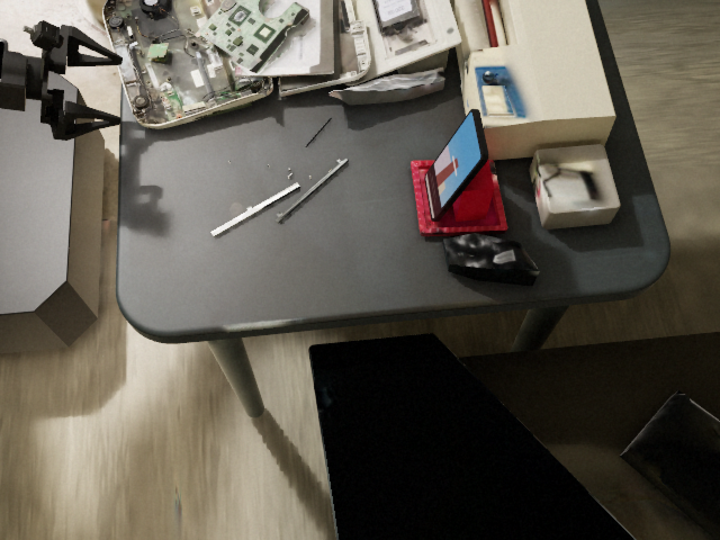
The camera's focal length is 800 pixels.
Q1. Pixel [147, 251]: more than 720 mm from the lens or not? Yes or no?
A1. Yes

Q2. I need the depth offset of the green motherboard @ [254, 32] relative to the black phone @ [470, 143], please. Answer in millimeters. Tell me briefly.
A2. It's 206 mm deeper.

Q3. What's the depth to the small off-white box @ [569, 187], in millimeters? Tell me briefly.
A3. Around 1096 mm.

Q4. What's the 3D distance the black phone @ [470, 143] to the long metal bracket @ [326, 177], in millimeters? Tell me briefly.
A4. Roughly 236 mm.

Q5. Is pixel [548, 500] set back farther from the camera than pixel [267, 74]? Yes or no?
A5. No

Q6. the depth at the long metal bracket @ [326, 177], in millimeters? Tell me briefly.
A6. The depth is 1153 mm.

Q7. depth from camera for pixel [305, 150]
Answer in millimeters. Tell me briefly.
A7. Looks like 1175 mm.

